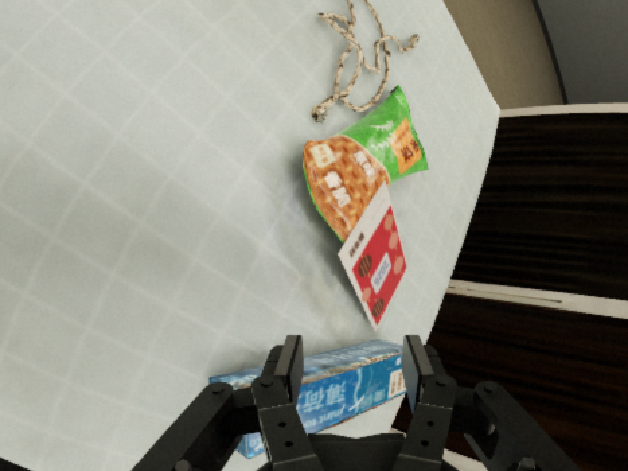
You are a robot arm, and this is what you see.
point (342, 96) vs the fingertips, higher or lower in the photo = higher
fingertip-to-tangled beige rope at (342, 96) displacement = left: 0.7 cm; up: 15.0 cm; forward: 21.1 cm
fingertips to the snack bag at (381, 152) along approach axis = 19.1 cm
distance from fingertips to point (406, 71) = 38.7 cm
